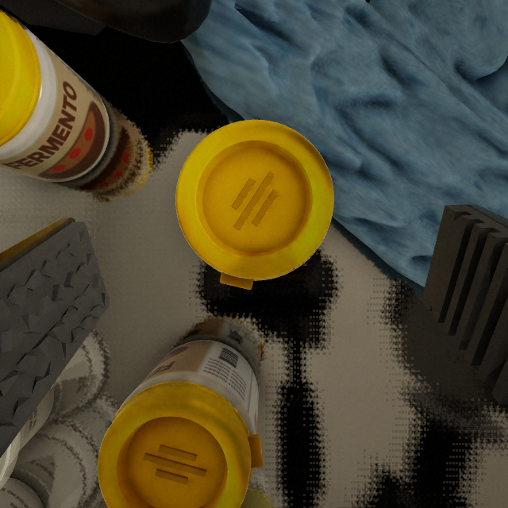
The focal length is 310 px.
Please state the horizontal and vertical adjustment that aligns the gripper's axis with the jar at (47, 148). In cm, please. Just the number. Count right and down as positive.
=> -9.1, -1.3
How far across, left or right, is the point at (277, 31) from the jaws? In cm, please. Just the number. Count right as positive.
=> 0.5
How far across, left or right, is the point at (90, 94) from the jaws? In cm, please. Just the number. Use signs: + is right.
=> -8.3
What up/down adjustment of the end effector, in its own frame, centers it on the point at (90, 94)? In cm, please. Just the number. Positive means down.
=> -3.3
